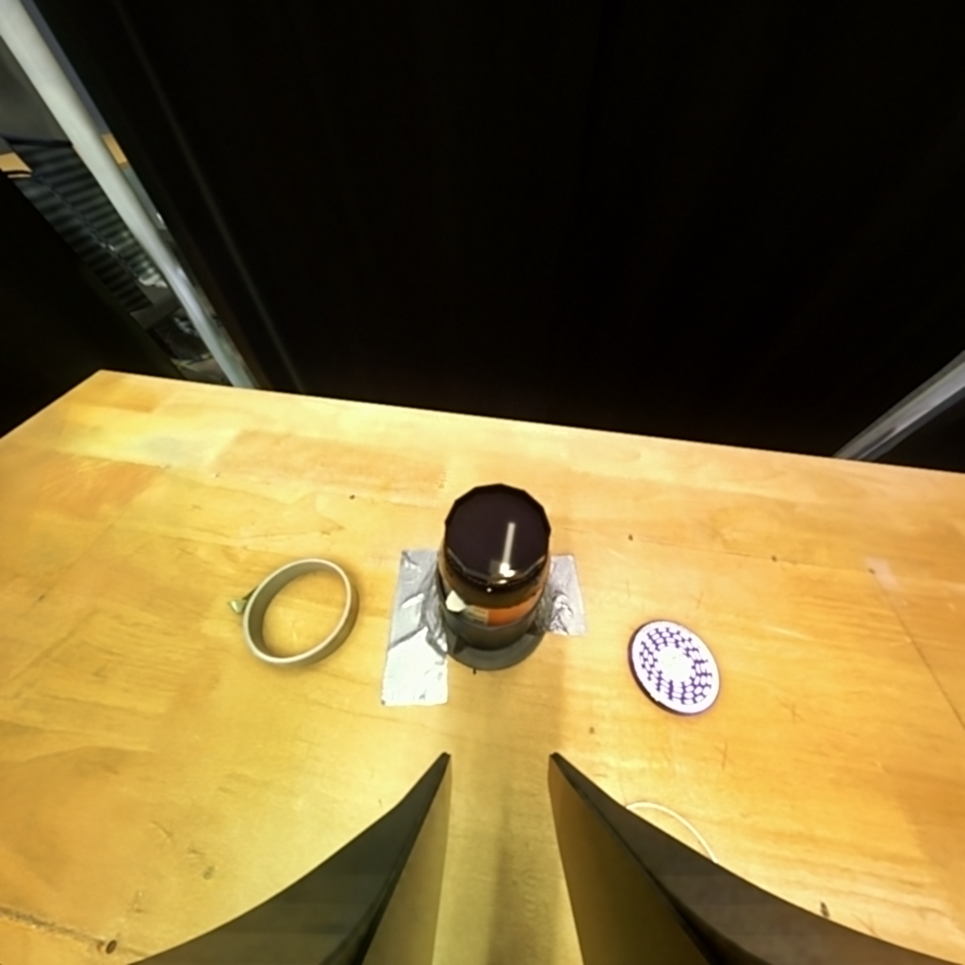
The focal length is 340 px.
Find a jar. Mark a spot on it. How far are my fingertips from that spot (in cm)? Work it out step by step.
Where the fingertips would meet: pixel (499, 763), depth ≈ 9.9 cm
Jar: pixel (499, 574), depth ≈ 17.1 cm
Ahead = object depth - fingertip depth = 17.1 - 9.9 = 7.2 cm
Right of the fingertips ≈ 0.4 cm
Down from the fingertips ≈ -3.6 cm
Straight-line distance = √(ahead² + right² + down²) = √(7.2² + 0.4² + (-3.6)²) = 8.1 cm
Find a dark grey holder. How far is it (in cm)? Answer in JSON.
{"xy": [473, 643], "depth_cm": 25.5}
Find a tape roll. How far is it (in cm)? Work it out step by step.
Pixel: (282, 576)
Edge pixels: (273, 572), (328, 656)
Span in the image = √((328 - 273)² + (656 - 572)²) = 100 px
Real span ≈ 8.6 cm
Depth = focal length · real span / span in the image = 340 · 8.6 / 100 = 29.2 cm
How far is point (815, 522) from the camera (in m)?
0.348
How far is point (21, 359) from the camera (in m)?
0.455
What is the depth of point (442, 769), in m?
0.084
